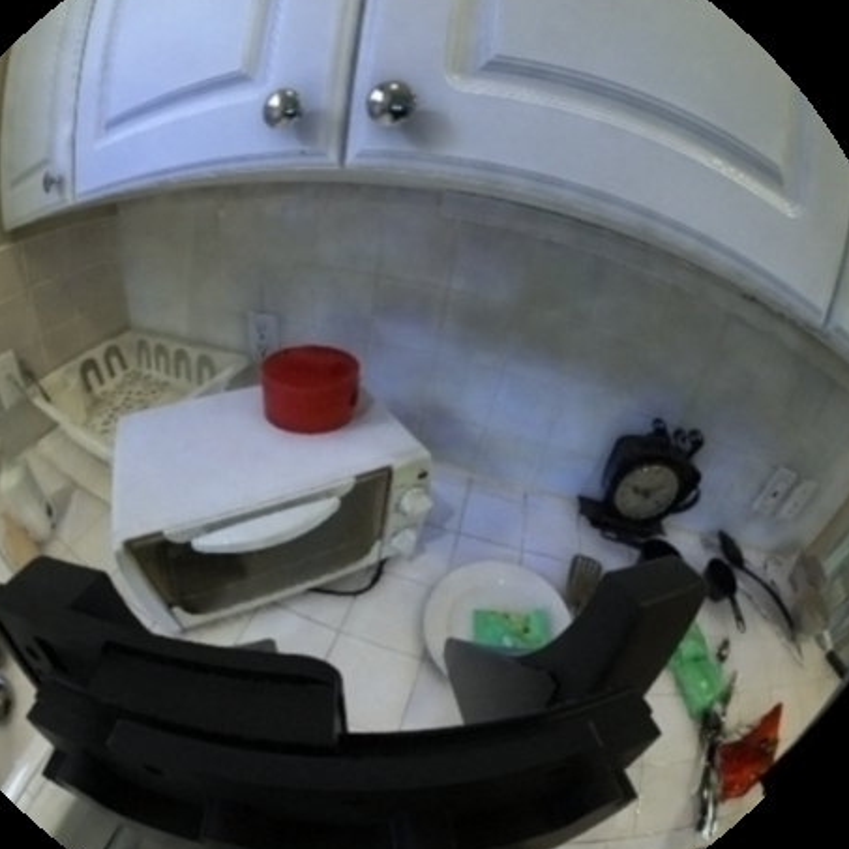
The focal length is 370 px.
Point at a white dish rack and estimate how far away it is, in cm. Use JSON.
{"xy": [72, 394], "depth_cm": 57.7}
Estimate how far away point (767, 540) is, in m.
0.503
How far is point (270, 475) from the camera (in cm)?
35.2
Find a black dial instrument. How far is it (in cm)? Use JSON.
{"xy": [636, 497], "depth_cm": 52.1}
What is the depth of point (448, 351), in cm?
57.3
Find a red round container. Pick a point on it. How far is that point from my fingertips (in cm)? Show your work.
Where the fingertips would meet: pixel (360, 649), depth ≈ 13.6 cm
Red round container: pixel (300, 400), depth ≈ 38.1 cm
Forward = object depth - fingertip depth = 38.1 - 13.6 = 24.5 cm
Right of the fingertips ≈ -7.9 cm
Down from the fingertips ≈ -12.2 cm
Distance = sqrt(forward^2 + right^2 + down^2) = sqrt(24.5^2 + (-7.9)^2 + (-12.2)^2) = 28.5 cm
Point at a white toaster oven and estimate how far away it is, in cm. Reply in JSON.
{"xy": [222, 538], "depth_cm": 28.5}
